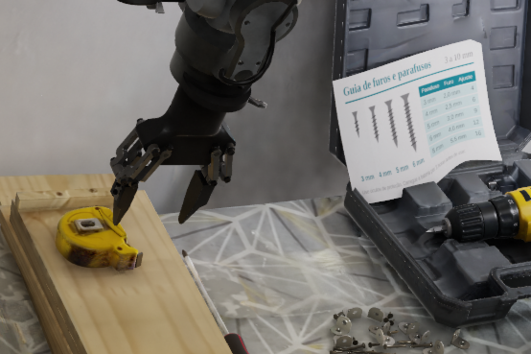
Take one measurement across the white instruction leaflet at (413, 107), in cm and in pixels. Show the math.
True span ≈ 13.5 cm
Edge pixels: (401, 59), (432, 181)
Span in pixels = √((432 − 401)² + (181 − 59)²) = 126 px
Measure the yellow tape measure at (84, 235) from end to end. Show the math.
True span ≈ 6.8 cm
Edge pixels: (55, 232), (127, 240)
Span in pixels = √((127 − 55)² + (240 − 232)²) = 72 px
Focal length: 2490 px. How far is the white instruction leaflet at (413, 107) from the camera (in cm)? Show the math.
Distance = focal length × true span / span in pixels = 2490 × 13.5 / 126 = 266.8 cm
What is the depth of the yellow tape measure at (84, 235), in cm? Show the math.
Distance = focal length × true span / span in pixels = 2490 × 6.8 / 72 = 235.2 cm
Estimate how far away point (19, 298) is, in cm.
240.9
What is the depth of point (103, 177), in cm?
255.4
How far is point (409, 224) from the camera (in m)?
2.614
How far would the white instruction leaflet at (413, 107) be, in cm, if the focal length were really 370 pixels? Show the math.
Distance = focal length × true span / span in pixels = 370 × 13.5 / 126 = 39.6 cm
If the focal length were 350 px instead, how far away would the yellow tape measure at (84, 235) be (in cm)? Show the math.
Distance = focal length × true span / span in pixels = 350 × 6.8 / 72 = 33.1 cm
